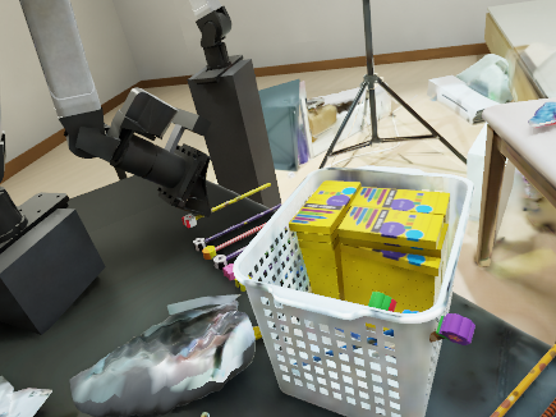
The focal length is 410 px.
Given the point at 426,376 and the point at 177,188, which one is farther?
the point at 177,188

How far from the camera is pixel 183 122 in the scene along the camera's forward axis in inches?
25.14

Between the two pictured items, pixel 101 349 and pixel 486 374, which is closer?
pixel 486 374

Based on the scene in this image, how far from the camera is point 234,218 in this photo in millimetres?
797

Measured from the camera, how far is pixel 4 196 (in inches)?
21.11

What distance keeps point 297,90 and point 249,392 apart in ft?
4.717

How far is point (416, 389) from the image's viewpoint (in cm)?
36.0

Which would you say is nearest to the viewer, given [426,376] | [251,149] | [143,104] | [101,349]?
[426,376]

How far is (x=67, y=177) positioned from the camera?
2.203 metres

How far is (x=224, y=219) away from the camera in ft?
2.612

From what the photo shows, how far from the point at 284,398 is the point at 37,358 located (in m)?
0.320

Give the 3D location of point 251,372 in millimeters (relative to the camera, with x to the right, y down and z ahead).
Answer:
(-32, 191, 485)

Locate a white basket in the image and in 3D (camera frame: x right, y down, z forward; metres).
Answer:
(363, 389), at (0.077, 0.164, 0.387)

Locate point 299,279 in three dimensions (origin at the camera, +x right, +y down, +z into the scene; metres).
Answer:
(0.026, 0.086, 0.510)

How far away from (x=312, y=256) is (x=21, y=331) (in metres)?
0.420

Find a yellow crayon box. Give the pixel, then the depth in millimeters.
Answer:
(442, 204), 470 millimeters

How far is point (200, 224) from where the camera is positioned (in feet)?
2.587

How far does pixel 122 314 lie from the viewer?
0.591m

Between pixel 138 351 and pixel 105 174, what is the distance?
184.2 centimetres
